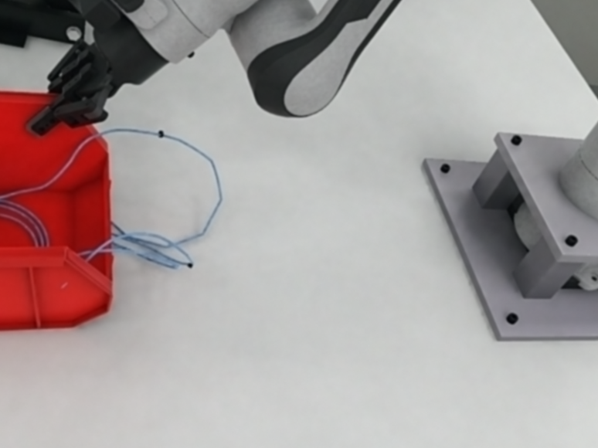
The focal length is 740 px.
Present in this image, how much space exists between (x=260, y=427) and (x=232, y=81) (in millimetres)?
579

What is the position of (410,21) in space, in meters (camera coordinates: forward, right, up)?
(1.426, 0.210, 0.382)

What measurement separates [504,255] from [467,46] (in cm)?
53.6

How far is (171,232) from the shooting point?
911 millimetres

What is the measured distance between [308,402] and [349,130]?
0.48 meters

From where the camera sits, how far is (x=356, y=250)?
0.98 m

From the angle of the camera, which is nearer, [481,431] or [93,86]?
[93,86]

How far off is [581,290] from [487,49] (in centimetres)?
58.3

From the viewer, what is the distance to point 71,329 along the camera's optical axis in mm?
780

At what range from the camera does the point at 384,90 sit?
4.090ft

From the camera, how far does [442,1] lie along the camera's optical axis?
4.964ft

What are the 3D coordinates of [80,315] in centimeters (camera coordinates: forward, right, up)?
(78.1, -23.3, -9.8)

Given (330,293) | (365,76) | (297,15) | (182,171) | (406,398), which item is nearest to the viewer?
(297,15)

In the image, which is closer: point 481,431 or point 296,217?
point 481,431

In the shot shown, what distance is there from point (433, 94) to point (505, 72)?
19.8cm

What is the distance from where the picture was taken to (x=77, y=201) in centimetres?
88.3

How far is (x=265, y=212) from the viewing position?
979mm

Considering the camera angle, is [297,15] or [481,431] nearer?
[297,15]

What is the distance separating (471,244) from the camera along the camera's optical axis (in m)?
1.03

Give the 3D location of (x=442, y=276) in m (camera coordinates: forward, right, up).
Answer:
(0.993, 0.190, -0.070)

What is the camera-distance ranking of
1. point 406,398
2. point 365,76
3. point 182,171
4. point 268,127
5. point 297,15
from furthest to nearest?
point 365,76 > point 268,127 > point 182,171 > point 406,398 > point 297,15

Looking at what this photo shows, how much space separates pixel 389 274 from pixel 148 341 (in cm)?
33.5

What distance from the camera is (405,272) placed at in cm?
98.0
